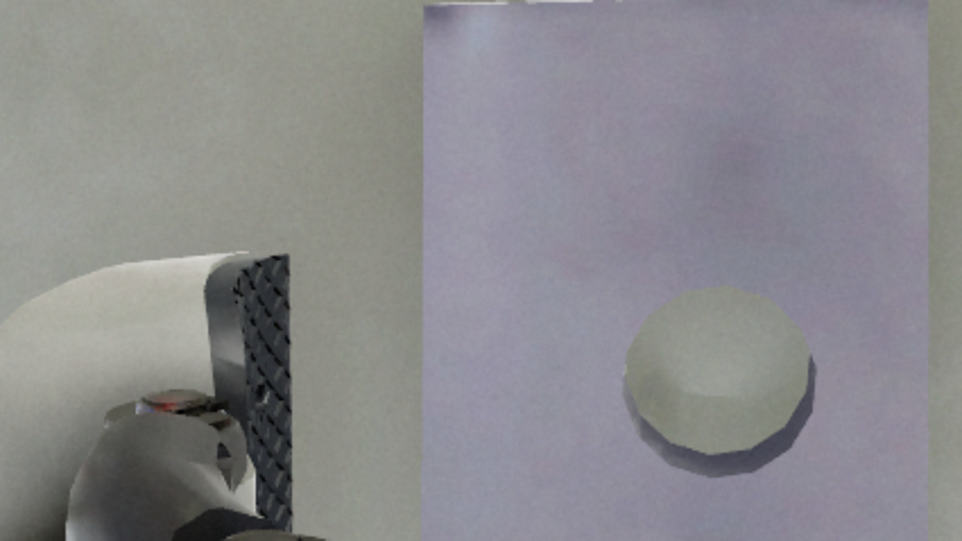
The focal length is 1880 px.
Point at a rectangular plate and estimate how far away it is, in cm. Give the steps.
Location: (739, 118)
Edge pixels: (423, 303), (927, 303)
Apparent size = 927 - 423 = 504 px
Physical size ≈ 4.9 cm
Distance = focal length * physical size / apparent size = 1880 * 4.9 / 504 = 18.3 cm
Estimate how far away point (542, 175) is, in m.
0.181
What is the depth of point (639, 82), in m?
0.180
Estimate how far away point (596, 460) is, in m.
0.183
